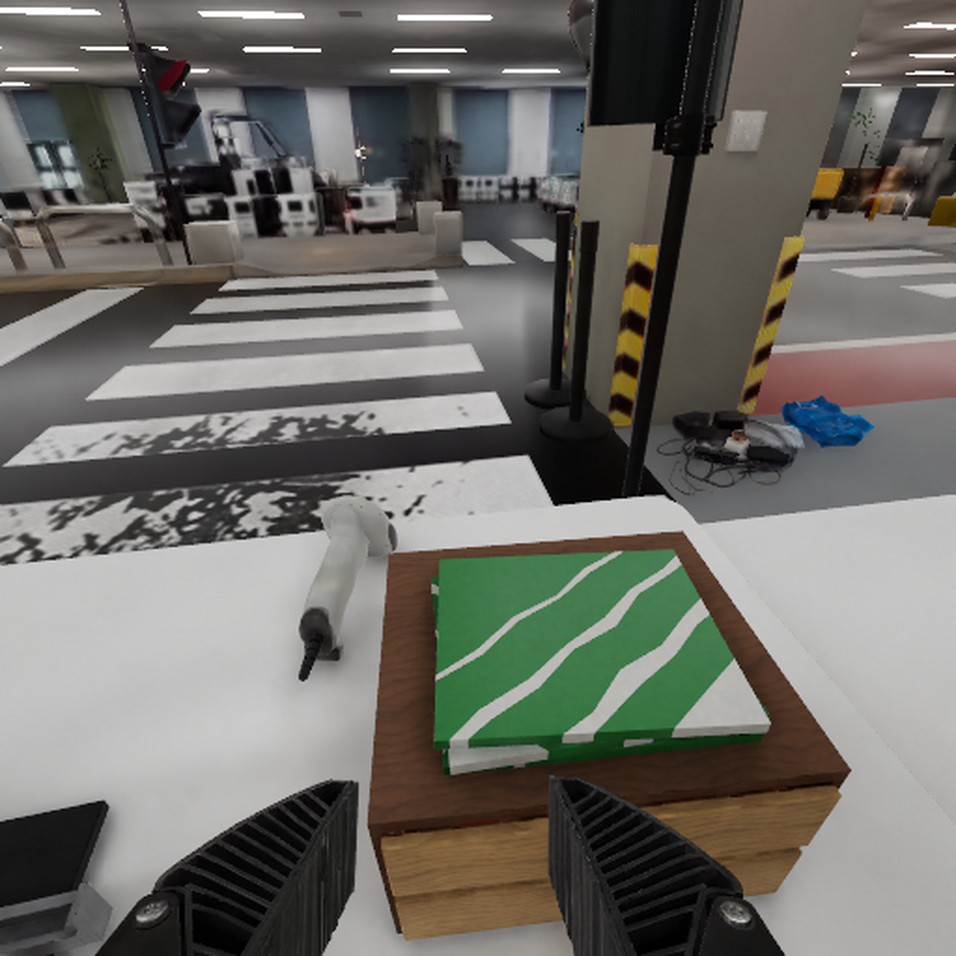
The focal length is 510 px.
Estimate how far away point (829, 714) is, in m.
0.385
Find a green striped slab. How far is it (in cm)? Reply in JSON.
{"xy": [564, 682], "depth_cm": 24.8}
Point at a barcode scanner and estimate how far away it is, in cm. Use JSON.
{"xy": [329, 600], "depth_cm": 42.3}
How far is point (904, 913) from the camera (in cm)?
28.4
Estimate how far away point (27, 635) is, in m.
0.465
